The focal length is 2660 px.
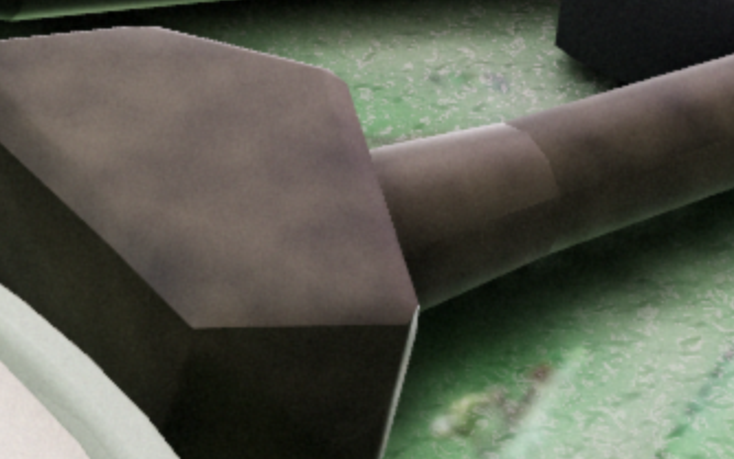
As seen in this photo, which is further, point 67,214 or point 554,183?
point 554,183

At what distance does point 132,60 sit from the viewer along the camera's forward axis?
30.0cm

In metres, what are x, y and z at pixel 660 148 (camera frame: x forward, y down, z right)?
(0.318, -0.010, 0.035)

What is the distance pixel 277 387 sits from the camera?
277mm

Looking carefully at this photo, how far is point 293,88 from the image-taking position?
0.300 metres

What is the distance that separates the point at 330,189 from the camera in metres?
0.288

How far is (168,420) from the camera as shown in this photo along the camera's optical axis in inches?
10.98

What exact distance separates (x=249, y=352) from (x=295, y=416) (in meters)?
0.010

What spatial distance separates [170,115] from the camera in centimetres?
29.2

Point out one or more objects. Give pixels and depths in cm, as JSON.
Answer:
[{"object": "hammer", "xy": [209, 181], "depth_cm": 28.5}]

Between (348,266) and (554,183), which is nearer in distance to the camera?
(348,266)

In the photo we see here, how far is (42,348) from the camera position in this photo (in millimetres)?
111

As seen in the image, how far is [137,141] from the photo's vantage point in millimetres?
288

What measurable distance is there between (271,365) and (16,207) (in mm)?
36

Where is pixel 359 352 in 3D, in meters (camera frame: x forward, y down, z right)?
(0.277, 0.013, -0.001)

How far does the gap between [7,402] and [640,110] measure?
8.56 inches
